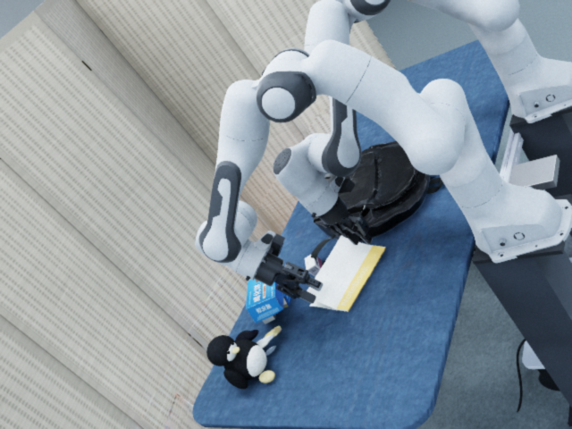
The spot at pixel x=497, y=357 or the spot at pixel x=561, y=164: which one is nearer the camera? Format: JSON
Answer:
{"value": "spot at pixel x=561, y=164"}
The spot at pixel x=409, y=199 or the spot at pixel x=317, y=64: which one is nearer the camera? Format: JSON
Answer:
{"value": "spot at pixel x=317, y=64"}
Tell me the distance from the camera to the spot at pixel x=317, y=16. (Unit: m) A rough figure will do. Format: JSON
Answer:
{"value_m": 1.5}
